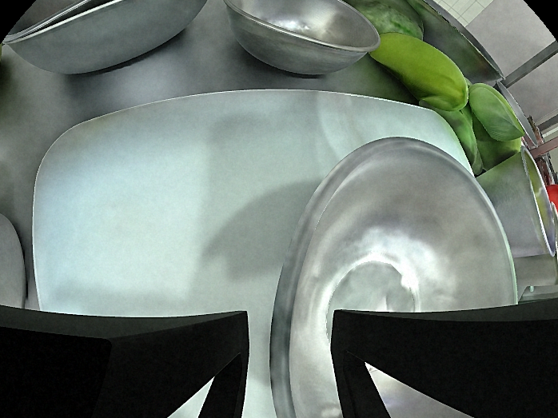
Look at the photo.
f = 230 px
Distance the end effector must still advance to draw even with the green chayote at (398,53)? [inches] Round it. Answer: 6 in
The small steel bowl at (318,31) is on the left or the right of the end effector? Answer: right
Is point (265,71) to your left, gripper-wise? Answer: yes
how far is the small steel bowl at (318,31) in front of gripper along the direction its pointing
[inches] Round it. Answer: 6 in
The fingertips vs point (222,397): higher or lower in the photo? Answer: higher
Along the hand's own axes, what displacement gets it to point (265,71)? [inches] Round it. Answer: left by 1 in, up by 7 in, forward by 5 in
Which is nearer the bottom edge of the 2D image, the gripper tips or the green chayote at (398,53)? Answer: the gripper tips
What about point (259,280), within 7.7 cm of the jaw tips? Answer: yes
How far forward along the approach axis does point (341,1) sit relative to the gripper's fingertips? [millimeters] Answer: 124 mm
